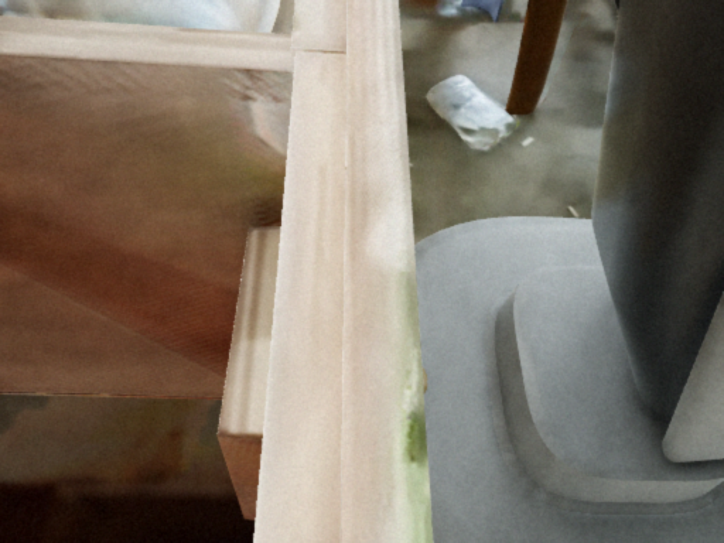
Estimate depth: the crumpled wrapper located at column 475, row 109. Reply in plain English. The distance from the camera to the crumpled wrapper located at column 475, row 109 is 129.9 centimeters.
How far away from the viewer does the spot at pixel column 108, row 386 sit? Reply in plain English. From the lens, the spot at pixel column 108, row 386 is about 44.0 centimeters away.
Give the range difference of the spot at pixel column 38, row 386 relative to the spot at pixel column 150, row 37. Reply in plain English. The range offset of the spot at pixel column 38, row 386 beyond the spot at pixel column 150, row 37 is 21.7 centimeters.
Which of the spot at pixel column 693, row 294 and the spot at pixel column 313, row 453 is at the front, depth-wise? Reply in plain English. Of the spot at pixel column 693, row 294 and the spot at pixel column 313, row 453, the camera is closer to the spot at pixel column 313, row 453.
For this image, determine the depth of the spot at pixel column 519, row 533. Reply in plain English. The camera is separated from the spot at pixel column 519, row 533 by 60.2 centimeters.
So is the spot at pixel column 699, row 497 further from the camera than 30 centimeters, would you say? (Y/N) Y
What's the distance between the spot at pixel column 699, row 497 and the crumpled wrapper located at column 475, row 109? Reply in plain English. The crumpled wrapper located at column 475, row 109 lies at a distance from the spot at pixel column 699, row 497 of about 88.7 centimeters.
